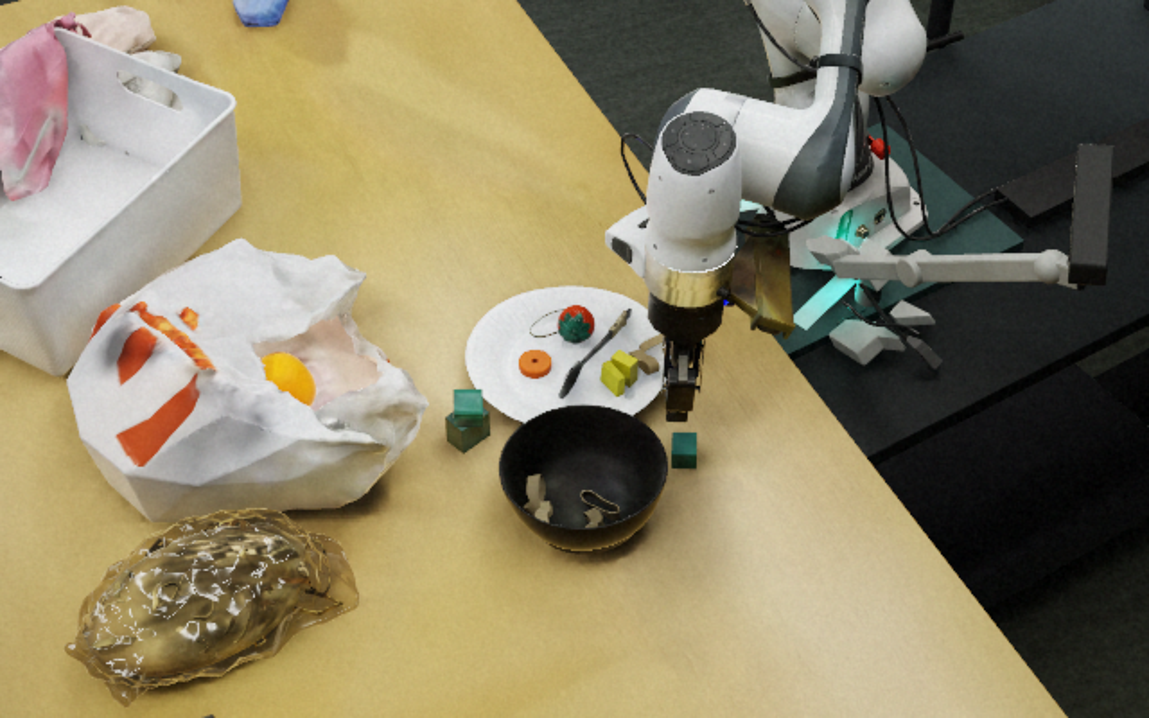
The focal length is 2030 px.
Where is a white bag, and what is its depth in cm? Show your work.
Location: (146, 383)
Edges: (97, 465), (362, 336)
Apparent size = √((362 − 97)² + (465 − 336)²) = 295 px
Physical size ≈ 31.7 cm
Distance = focal length × physical size / apparent size = 2030 × 31.7 / 295 = 218.1 cm
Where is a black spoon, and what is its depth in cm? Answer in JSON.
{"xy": [623, 318], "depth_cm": 224.7}
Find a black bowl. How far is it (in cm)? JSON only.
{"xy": [607, 451], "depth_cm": 211.5}
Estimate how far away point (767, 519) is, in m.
2.078
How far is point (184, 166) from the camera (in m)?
2.255
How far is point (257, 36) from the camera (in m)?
2.653
